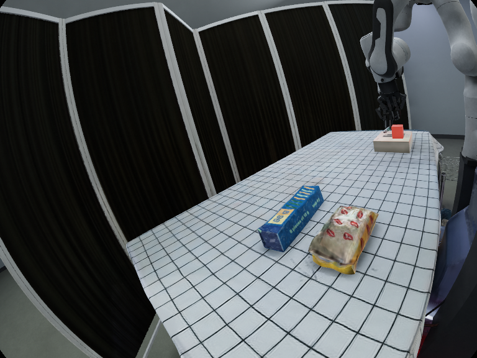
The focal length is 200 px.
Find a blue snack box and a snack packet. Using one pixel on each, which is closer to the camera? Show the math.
Blue snack box: at (276, 229), depth ≈ 36.5 cm
Snack packet: at (341, 236), depth ≈ 29.1 cm
Compare the depths: 29.1 < 36.5
Closer to the camera: snack packet
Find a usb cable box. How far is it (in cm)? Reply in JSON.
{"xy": [385, 148], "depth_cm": 66.6}
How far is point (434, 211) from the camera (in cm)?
28.5
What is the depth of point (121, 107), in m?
0.75
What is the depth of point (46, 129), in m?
0.48
